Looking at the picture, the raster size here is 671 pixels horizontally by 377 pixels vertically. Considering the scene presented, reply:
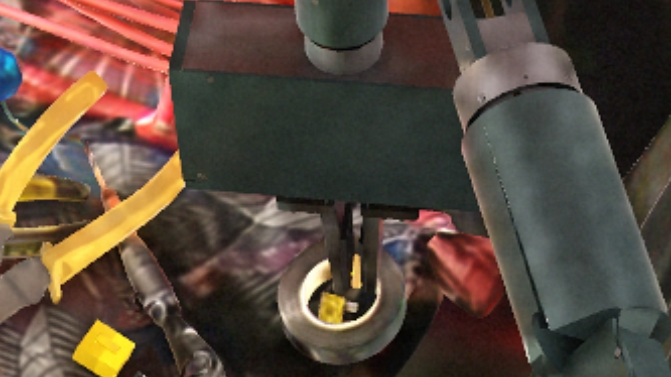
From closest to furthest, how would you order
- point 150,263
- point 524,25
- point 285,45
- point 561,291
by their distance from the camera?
1. point 561,291
2. point 524,25
3. point 285,45
4. point 150,263

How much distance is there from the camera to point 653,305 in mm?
989

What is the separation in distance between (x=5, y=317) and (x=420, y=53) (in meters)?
0.259

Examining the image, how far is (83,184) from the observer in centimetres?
141.1

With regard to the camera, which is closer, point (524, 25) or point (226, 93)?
point (524, 25)

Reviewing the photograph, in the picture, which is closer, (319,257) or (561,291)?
(561,291)

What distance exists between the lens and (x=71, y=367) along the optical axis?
1.341 metres

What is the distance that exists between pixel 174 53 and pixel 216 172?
71 millimetres

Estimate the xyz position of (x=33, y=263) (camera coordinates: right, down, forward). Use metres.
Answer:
(-0.147, 0.036, 1.361)

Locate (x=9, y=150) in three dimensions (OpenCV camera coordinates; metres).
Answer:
(-0.169, -0.020, 1.447)

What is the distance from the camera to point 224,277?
4.591 feet

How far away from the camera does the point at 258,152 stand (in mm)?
1257

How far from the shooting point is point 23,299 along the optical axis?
1.349m

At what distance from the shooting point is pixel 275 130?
4.079 feet

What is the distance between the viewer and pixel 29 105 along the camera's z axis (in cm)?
149.0

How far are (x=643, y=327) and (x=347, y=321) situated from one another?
406 mm

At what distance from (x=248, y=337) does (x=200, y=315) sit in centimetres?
2.6
